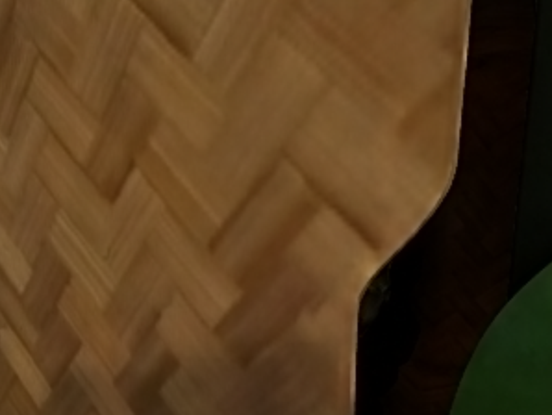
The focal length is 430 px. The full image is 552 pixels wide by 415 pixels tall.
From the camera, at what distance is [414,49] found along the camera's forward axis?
0.086 metres

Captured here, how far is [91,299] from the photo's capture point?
159 millimetres

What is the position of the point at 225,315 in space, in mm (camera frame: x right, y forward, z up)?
(-14, 123, -32)

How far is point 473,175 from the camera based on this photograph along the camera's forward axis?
1.268 ft

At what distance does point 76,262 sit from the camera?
161 millimetres

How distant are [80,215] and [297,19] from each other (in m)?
0.104

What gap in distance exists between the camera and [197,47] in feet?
0.390

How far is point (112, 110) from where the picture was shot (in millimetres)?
142

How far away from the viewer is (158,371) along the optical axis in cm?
14.3

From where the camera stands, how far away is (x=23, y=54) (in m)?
0.164

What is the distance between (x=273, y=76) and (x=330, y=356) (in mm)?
70

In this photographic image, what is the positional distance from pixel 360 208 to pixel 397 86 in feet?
0.088

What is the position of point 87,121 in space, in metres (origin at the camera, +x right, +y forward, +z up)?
(-0.062, 0.149, 0.028)

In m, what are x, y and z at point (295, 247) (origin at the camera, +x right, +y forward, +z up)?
(0.005, 0.107, -0.011)

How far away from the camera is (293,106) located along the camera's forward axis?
10.3 centimetres
